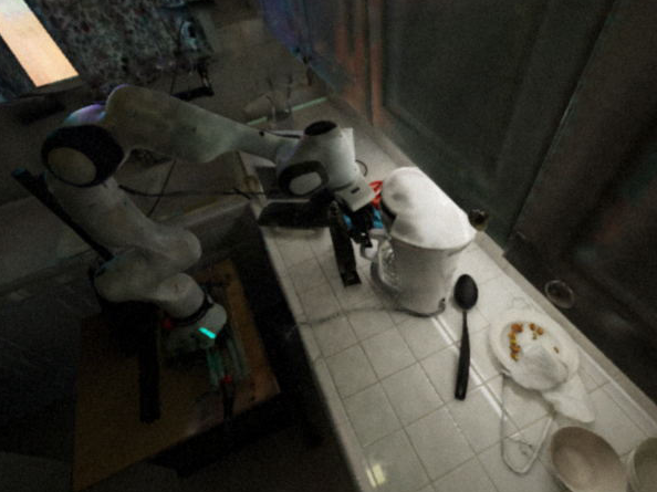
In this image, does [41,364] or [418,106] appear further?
[41,364]

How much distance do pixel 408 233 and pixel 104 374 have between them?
1105 mm

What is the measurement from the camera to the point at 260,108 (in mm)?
1722

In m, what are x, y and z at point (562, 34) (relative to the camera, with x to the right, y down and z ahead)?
(0.191, -0.173, 0.258)

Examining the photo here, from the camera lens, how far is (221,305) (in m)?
1.134

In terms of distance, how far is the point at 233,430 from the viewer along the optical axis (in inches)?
53.08

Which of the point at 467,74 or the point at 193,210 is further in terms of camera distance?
the point at 193,210

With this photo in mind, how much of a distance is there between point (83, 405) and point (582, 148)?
138.0cm

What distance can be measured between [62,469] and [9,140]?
1.522 meters

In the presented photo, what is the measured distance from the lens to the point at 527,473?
0.653 meters

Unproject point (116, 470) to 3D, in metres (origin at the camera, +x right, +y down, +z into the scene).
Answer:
(-0.586, 0.621, 0.896)

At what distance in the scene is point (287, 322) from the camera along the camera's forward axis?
6.513ft

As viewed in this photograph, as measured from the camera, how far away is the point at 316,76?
1.720 meters

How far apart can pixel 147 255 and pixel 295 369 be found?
124.8 centimetres

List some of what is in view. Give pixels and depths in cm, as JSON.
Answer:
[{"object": "white plate", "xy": [562, 342], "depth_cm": 77.7}, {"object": "crumpled white napkin", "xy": [531, 370], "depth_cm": 72.0}, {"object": "black serving spoon", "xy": [461, 374], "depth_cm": 76.4}, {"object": "bowl", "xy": [594, 482], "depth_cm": 62.4}]

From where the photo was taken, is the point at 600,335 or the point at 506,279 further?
the point at 506,279

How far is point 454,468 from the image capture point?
0.676 m

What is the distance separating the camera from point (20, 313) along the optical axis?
1.285 m
